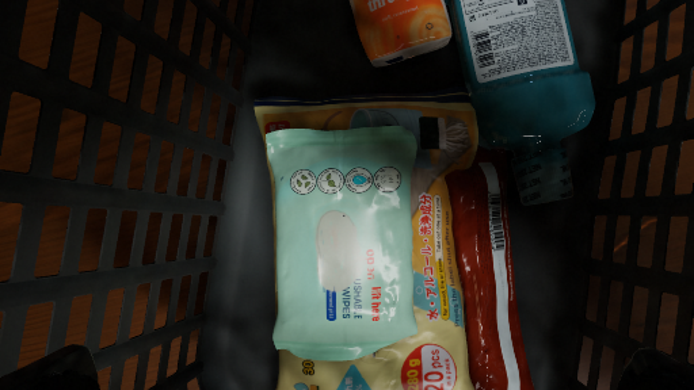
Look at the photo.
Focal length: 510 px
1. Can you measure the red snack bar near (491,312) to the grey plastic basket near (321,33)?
21.3 cm
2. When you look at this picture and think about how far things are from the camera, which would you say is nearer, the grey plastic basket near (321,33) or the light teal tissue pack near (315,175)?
The light teal tissue pack
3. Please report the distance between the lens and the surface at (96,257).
38.4 cm
